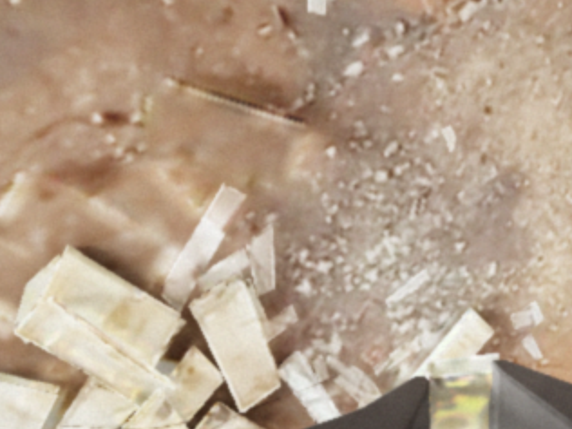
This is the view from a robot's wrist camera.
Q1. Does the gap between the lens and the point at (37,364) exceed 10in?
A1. No

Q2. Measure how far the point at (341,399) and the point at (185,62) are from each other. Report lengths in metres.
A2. Close to 0.114m.

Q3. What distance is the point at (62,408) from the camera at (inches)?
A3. The depth is 8.1in.

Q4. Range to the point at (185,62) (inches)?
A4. Close to 6.9in.

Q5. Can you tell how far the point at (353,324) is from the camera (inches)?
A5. The camera is 8.4in from the point at (353,324).

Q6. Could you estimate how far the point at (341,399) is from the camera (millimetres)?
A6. About 224mm from the camera.

